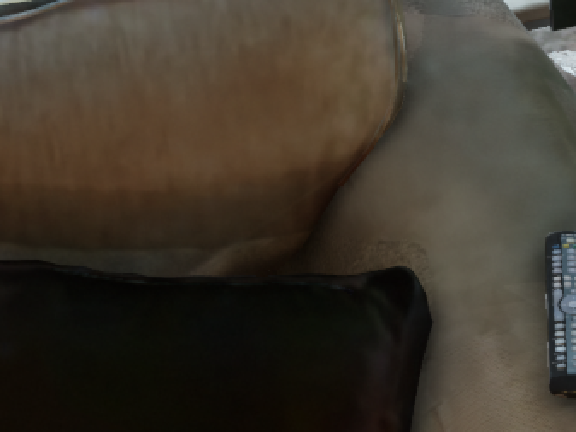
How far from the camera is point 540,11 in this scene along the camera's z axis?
4.699m

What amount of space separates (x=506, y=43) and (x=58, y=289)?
0.587m

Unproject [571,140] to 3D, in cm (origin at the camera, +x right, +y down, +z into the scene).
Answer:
(28.0, -7.4, 426.1)

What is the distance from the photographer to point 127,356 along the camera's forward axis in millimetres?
4033

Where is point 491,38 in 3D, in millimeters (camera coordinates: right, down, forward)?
(206, -180, 4370)

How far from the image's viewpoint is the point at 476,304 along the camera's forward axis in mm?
4081

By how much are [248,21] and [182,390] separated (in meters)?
0.399

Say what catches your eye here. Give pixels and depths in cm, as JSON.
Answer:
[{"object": "black remote", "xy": [563, 318], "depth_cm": 401.1}]

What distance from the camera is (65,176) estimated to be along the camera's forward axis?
420.5 cm

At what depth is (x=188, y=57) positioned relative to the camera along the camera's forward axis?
420.3 centimetres

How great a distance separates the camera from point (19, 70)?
4190 millimetres

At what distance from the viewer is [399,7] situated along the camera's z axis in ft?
14.019

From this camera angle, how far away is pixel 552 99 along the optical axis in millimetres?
4310
